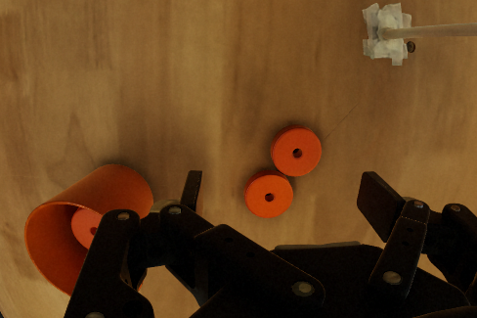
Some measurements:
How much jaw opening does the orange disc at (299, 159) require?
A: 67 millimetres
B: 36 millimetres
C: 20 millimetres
B
